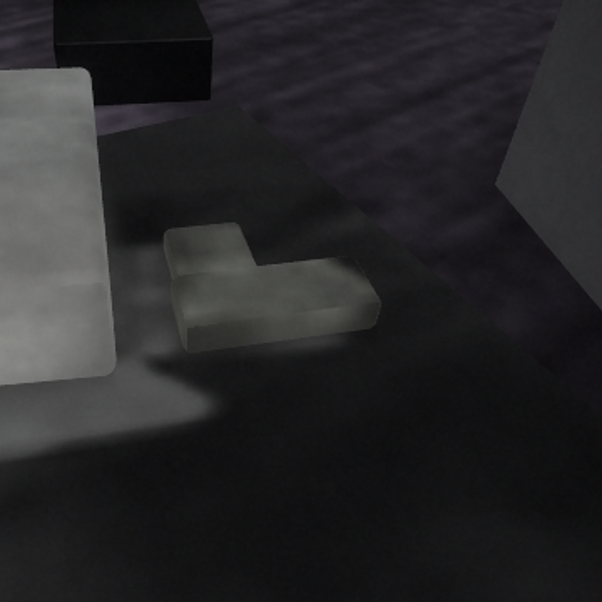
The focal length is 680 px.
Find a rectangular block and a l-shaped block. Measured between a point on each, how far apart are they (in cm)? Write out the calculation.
Rectangular block: at (20, 188), depth ≈ 18.1 cm
L-shaped block: at (316, 305), depth ≈ 18.3 cm
Offset in the image plane ≈ 8.5 cm
Depth offset = 18.3 - 18.1 = 0.2 cm
Straight-line distance = sqrt(offset in the image plane^2 + depth offset^2) = sqrt(8.5^2 + 0.2^2) = 8.5 cm
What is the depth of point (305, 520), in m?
0.15
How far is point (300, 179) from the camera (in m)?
0.25
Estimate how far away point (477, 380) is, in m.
0.18
